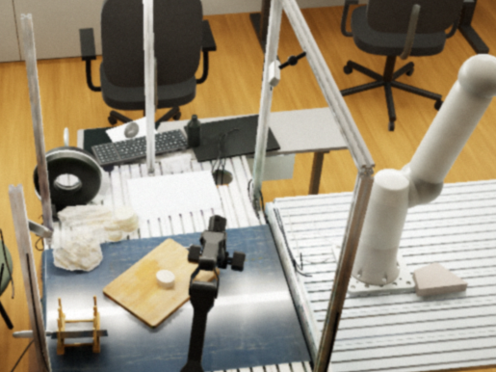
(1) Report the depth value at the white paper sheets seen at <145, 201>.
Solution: 3.11 meters.
